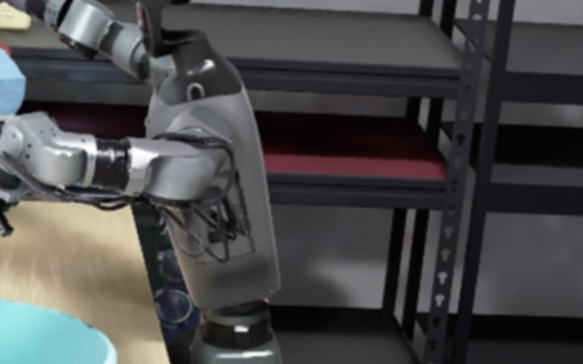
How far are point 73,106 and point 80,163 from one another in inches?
53.69

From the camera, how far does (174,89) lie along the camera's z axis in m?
3.092

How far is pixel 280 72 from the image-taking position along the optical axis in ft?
12.417

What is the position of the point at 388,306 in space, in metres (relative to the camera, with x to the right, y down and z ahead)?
(0.173, 0.222, 4.345)

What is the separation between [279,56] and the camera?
380.1 cm

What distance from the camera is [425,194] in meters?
3.884

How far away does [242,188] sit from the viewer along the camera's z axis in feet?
10.096

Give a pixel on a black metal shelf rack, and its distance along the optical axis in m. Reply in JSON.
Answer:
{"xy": [293, 49], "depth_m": 3.851}

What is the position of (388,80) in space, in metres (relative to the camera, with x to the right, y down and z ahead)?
(0.151, -0.159, 3.814)

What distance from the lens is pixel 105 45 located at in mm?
3350

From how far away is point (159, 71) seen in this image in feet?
10.617

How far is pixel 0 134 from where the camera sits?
283.5 cm

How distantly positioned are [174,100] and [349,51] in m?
0.841

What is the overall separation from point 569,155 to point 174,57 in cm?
117.8
